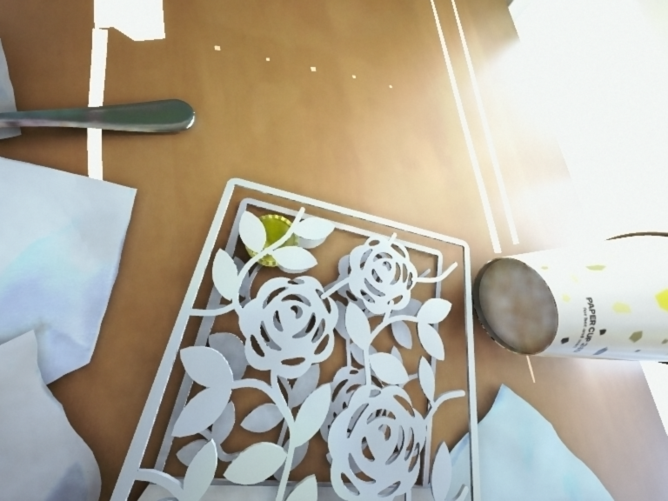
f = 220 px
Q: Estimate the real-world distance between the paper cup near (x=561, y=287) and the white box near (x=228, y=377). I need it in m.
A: 0.168 metres
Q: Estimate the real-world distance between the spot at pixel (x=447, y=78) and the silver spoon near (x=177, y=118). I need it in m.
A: 0.235 metres
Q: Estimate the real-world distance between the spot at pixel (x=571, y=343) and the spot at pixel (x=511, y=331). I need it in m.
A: 0.030 metres
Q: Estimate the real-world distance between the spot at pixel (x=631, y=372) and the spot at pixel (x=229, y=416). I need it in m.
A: 0.324 metres
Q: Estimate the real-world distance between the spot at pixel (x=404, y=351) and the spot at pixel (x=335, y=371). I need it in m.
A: 0.049 metres
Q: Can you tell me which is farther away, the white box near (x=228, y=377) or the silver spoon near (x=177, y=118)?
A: the silver spoon
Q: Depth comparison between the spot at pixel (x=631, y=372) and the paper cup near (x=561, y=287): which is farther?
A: the spot at pixel (x=631, y=372)
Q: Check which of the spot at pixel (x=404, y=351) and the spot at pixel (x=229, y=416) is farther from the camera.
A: the spot at pixel (x=404, y=351)
